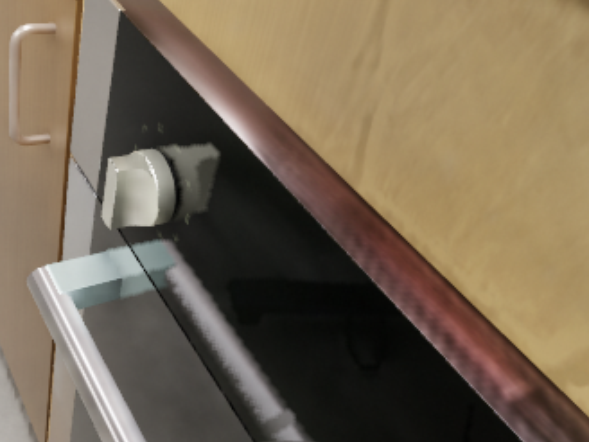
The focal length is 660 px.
Q: Using depth, how far is the oven knob at 135,202 from the surface at 259,247?
(1) 6 inches
(2) 3 inches
A: 2
Q: Give me the depth of the surface at 272,11.
(1) 50 inches
(2) 24 inches
(3) 107 inches
(4) 11 inches
A: 4
Q: Looking at this photo, what's the depth of the surface at 306,412?
(1) 34 inches
(2) 6 inches
(3) 19 inches
(4) 10 inches
A: 4
Q: Looking at this photo, what's the depth of the surface at 417,56?
(1) 9 inches
(2) 4 inches
(3) 19 inches
(4) 41 inches
A: 1
Q: Can you tell how far the oven knob at 135,202 is from the camera?
(1) 8 inches
(2) 12 inches
A: 2
Q: For this photo, is the surface at 566,266 or the surface at 47,408 closer to the camera?
(1) the surface at 47,408
(2) the surface at 566,266
A: 2
